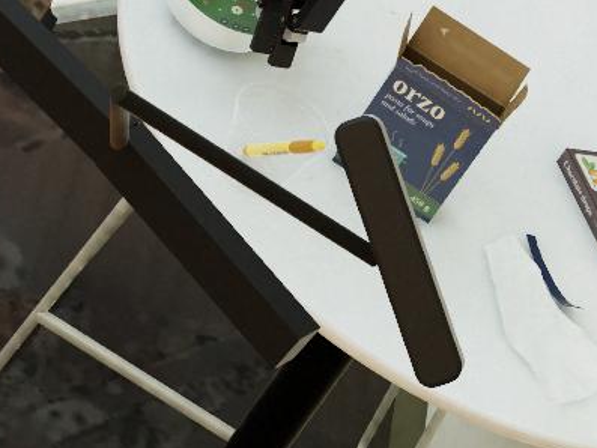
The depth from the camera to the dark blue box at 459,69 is two hundred eighty-four centimetres.
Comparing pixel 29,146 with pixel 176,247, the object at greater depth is pixel 29,146.
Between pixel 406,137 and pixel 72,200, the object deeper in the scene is pixel 72,200.
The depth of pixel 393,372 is two hundred seventy-one centimetres.
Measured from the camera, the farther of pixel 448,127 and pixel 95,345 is pixel 95,345.
